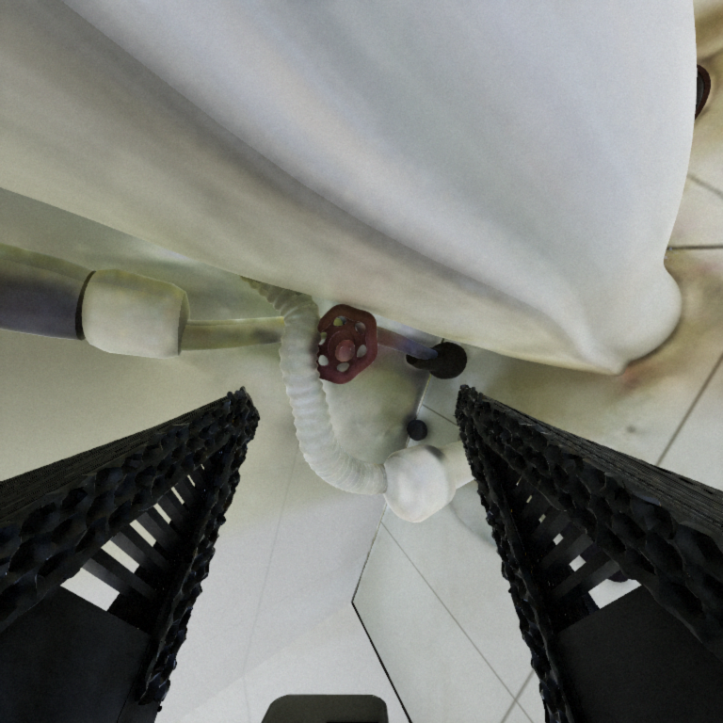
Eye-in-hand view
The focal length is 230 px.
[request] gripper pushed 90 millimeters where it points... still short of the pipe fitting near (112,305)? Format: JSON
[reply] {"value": false}
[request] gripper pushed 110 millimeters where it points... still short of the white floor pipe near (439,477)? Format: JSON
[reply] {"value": false}
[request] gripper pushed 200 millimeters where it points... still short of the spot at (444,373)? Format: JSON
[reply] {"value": true}
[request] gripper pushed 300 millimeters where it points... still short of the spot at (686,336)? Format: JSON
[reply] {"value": false}
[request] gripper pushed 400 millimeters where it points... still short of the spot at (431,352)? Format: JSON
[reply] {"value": false}
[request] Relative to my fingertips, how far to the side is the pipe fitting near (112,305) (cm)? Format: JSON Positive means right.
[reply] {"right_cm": -13.1}
